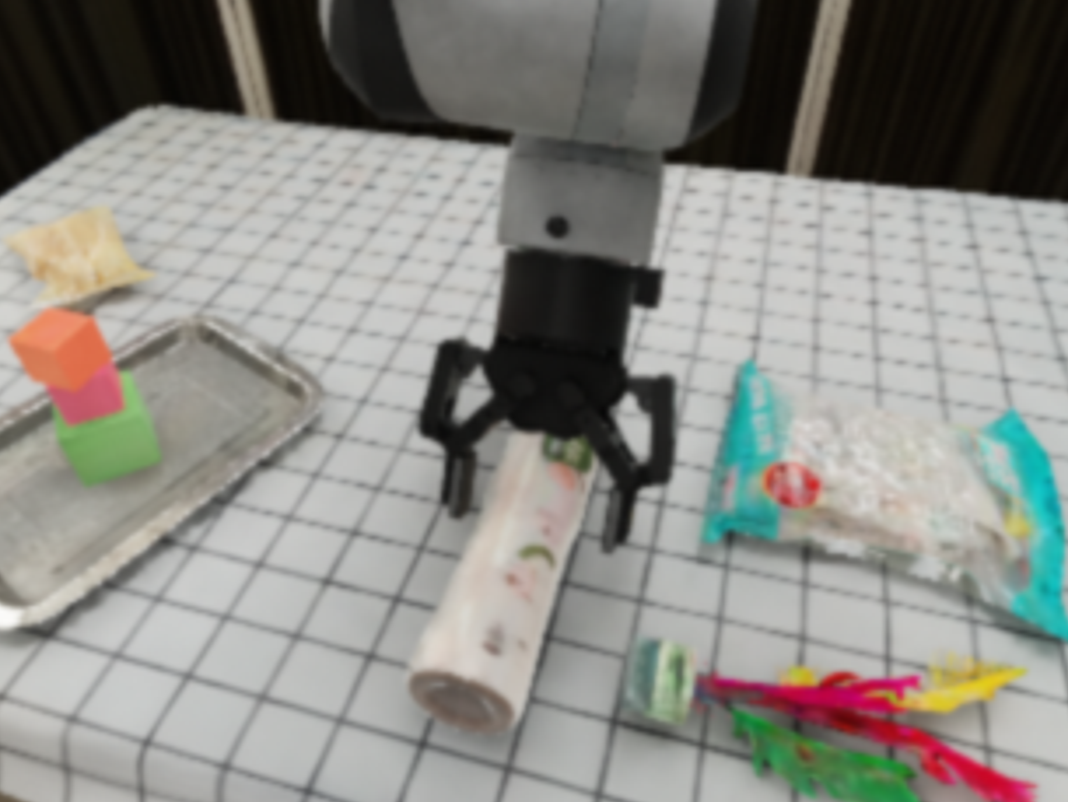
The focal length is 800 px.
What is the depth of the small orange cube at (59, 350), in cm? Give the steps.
Actual size ≈ 5.5 cm
Opposite edges: (28, 375), (95, 322)
Apparent size = √((95 − 28)² + (375 − 322)²) = 85 px
Distance from the camera = focal length × actual size ÷ apparent size = 800 × 5.5 ÷ 85 = 51.8 cm
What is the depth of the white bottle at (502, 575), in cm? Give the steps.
Actual size ≈ 5.5 cm
Opposite edges: (459, 561), (552, 592)
Apparent size = √((552 − 459)² + (592 − 561)²) = 98 px
Distance from the camera = focal length × actual size ÷ apparent size = 800 × 5.5 ÷ 98 = 44.9 cm
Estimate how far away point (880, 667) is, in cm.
45.2
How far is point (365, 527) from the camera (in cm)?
53.0
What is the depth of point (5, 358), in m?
0.665
